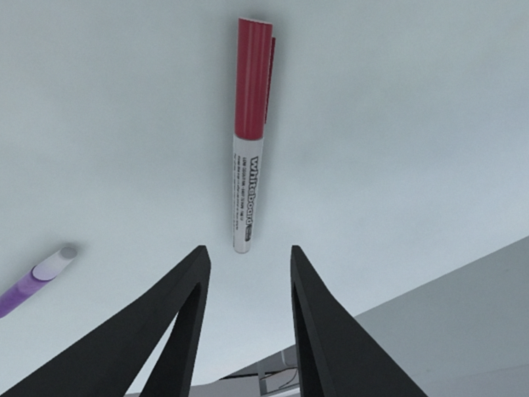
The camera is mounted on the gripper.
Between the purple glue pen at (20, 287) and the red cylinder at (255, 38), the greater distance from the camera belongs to the purple glue pen.
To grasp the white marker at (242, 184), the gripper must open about 0.6 inches.
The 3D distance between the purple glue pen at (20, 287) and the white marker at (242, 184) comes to 7.8 inches.
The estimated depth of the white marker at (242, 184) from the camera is 5.0 inches.
